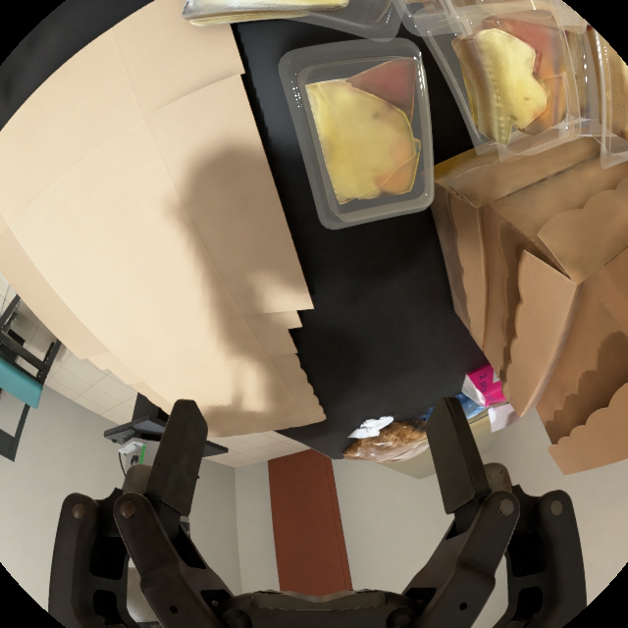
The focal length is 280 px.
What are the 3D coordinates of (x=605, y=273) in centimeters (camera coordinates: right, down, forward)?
(13.8, -1.9, 7.7)

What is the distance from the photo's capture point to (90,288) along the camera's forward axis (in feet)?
0.77

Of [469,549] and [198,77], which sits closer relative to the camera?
[469,549]

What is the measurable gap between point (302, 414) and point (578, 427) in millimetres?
441

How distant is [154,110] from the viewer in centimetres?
13.6

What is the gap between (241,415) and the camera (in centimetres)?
46.8

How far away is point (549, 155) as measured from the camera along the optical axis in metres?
0.13

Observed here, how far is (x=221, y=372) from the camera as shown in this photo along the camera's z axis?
0.36 metres

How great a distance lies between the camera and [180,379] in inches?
14.43

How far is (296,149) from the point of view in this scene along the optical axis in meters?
0.18

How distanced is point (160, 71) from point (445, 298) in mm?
373

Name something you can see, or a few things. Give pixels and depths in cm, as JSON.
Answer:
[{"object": "clear plastic container", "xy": [380, 86], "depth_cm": 11.3}, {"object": "furniture", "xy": [29, 394], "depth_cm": 89.9}, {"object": "flat cardboard box", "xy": [112, 185], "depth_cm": 16.8}, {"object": "brown cardboard box", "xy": [460, 183], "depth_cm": 15.5}]

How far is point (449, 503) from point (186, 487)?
8.6cm

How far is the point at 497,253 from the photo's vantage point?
0.517ft

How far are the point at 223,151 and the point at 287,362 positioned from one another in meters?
0.27

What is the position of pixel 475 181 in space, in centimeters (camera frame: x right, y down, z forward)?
(10.9, -9.0, 15.0)

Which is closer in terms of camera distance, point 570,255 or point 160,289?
point 570,255
